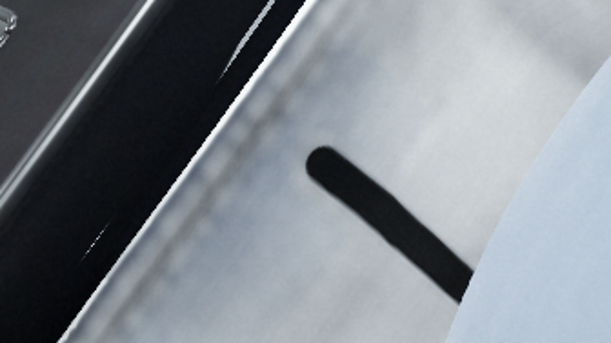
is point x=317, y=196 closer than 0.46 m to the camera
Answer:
Yes
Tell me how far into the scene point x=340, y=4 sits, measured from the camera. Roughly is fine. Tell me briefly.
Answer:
Somewhere near 0.19 m.
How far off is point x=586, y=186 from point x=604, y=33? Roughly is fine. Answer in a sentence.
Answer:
It's about 0.14 m.
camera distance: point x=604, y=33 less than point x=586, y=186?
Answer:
No
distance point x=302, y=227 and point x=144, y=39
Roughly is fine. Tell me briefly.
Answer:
Around 0.03 m.
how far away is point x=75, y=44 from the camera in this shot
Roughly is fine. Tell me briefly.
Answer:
About 0.21 m from the camera.
